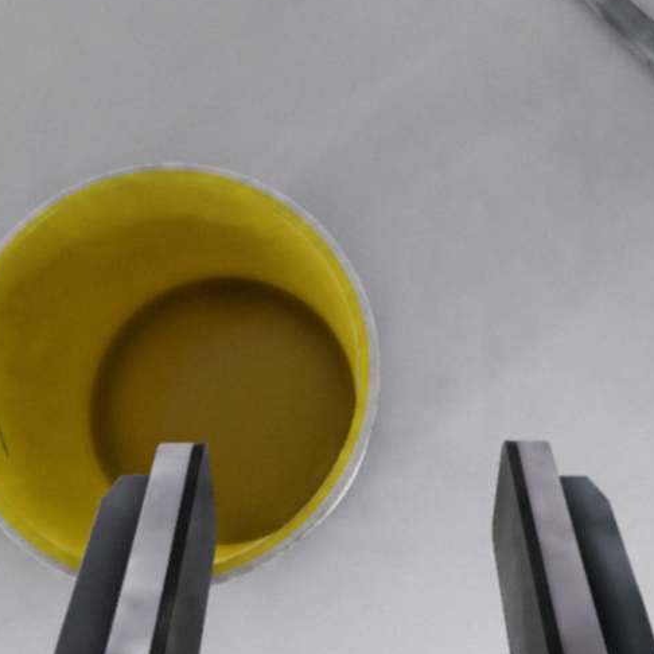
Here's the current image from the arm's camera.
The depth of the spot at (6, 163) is 28.4 cm.
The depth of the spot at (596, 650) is 10.2 cm.
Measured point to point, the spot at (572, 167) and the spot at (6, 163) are 17.3 cm apart.
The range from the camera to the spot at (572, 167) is 27.9 cm.
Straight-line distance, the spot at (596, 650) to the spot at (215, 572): 8.4 cm.
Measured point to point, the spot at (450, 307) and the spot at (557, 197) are 4.8 cm apart.
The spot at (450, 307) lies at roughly 27.3 cm from the camera.
